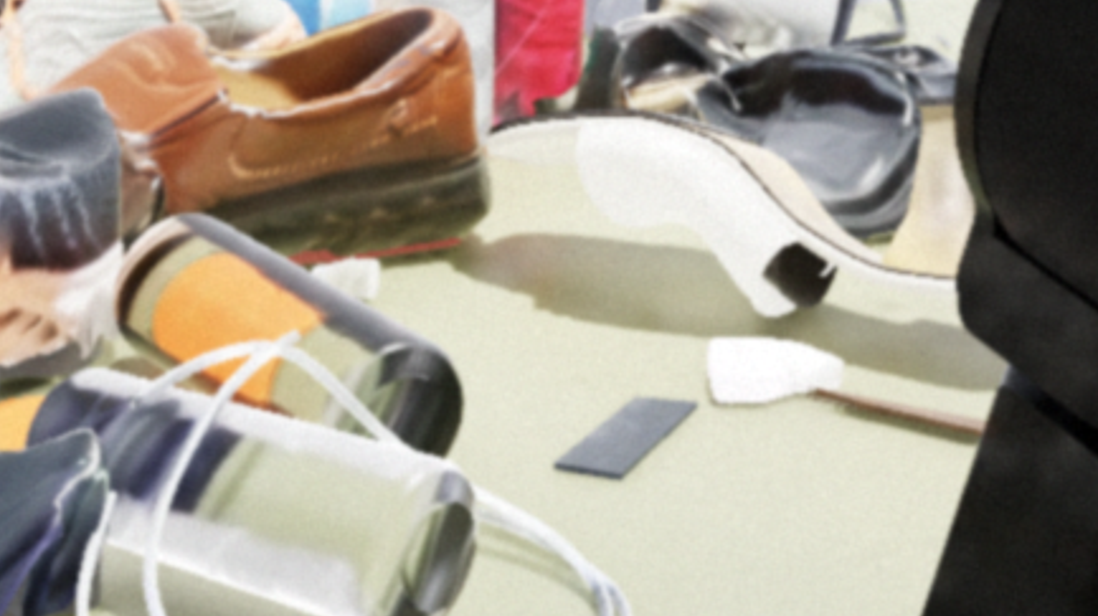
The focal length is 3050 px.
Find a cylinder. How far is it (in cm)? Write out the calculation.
Location: (290, 523)
Edge pixels: (296, 608), (355, 436)
Apparent size = √((355 - 296)² + (608 - 436)²) = 182 px
Actual size ≈ 6.0 cm
Distance from the camera = focal length × actual size / apparent size = 3050 × 6.0 / 182 = 100.5 cm
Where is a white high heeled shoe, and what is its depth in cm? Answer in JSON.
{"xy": [683, 181], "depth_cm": 125.3}
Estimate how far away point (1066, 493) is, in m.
0.72
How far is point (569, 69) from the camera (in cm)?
149.8
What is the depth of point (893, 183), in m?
1.41
